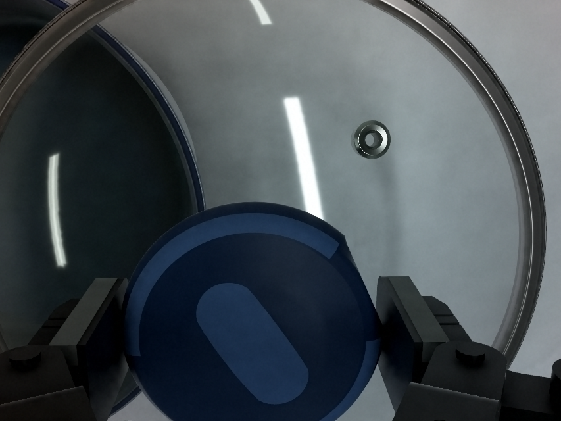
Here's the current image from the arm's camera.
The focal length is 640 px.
The point at (x=249, y=295) is at a depth of 13.3 cm.
The point at (x=33, y=74) is at a depth of 16.8 cm.
The point at (x=506, y=381) is at a depth of 11.0 cm.
